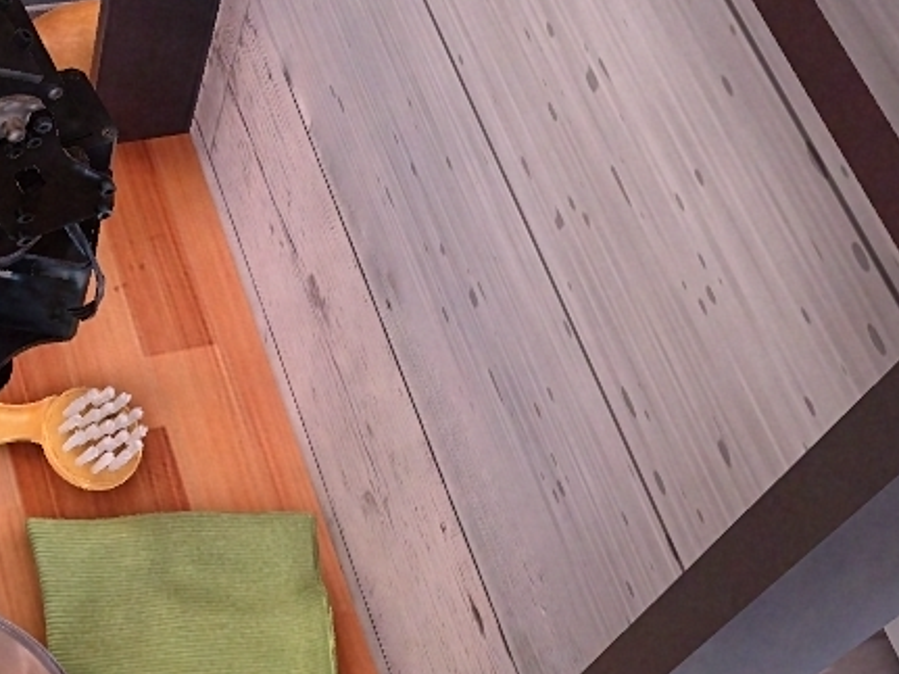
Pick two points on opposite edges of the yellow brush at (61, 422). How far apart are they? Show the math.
True size ≈ 5.0 cm
Edge pixels: (17, 404), (141, 456)
Size in the image = √((141 - 17)² + (456 - 404)²) = 134 px
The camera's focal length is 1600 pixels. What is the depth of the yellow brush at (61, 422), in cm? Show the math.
Depth = focal length × true size / size in the image = 1600 × 5.0 / 134 = 59.7 cm
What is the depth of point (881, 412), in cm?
22.4
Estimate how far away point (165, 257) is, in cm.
65.4
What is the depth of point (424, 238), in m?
0.47
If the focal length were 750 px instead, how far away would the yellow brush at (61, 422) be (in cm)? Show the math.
Depth = focal length × true size / size in the image = 750 × 5.0 / 134 = 28.0 cm
